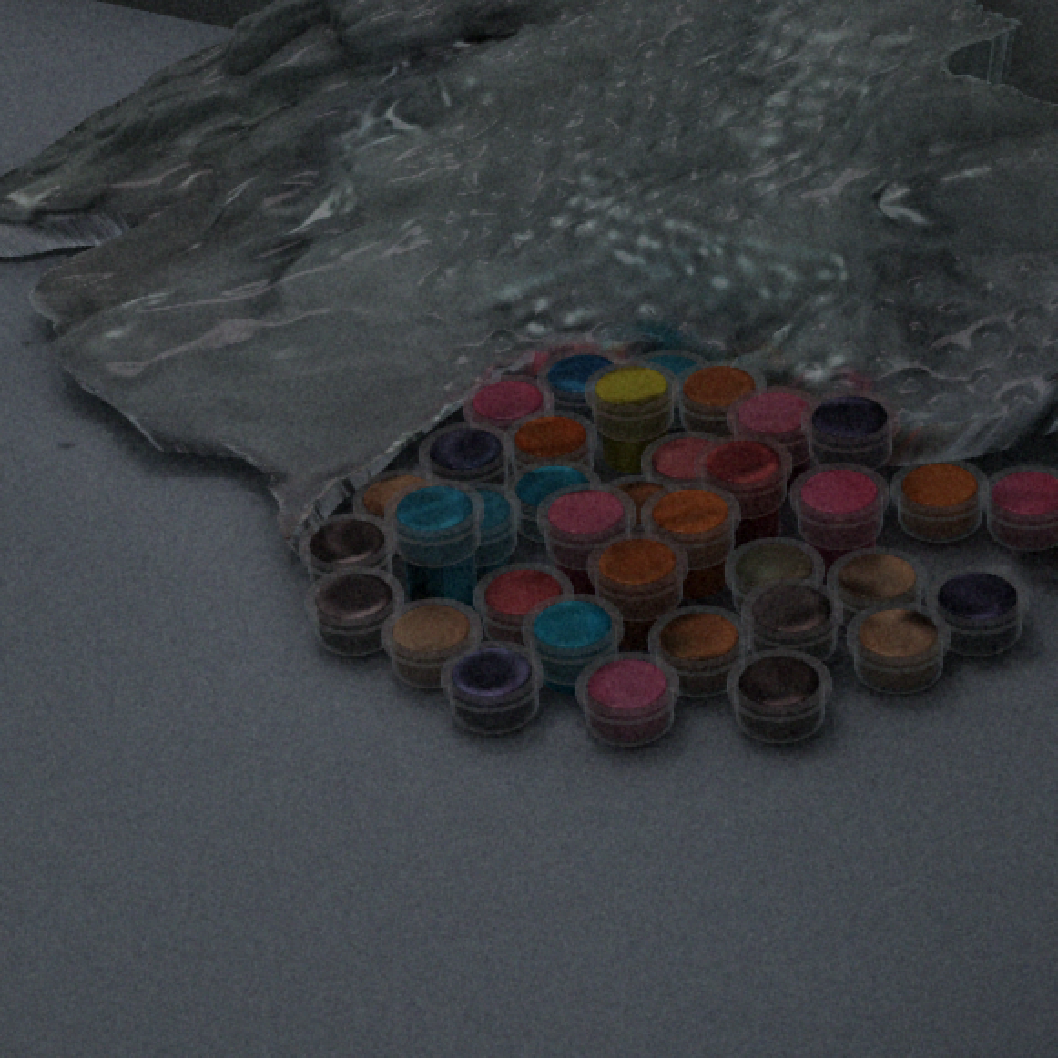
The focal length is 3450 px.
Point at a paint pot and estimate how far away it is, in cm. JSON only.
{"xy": [501, 689], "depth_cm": 83.9}
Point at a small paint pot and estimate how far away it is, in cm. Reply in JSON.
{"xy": [716, 521], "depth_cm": 87.1}
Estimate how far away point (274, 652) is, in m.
0.88
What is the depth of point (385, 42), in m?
1.02
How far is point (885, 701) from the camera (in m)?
0.84
